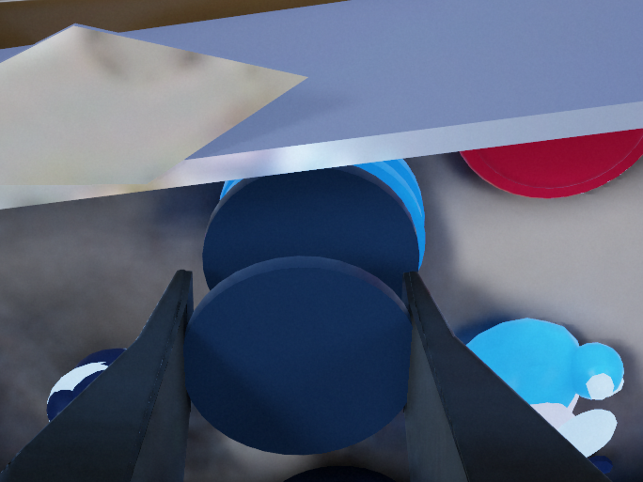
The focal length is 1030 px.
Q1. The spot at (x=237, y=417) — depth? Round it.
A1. Looks like 20cm.

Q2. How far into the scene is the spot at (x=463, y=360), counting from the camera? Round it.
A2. Its depth is about 18cm.

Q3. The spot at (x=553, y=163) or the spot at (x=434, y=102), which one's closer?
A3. The spot at (x=434, y=102) is closer.

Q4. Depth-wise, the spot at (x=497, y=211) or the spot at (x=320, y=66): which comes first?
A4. Should be the spot at (x=320, y=66).

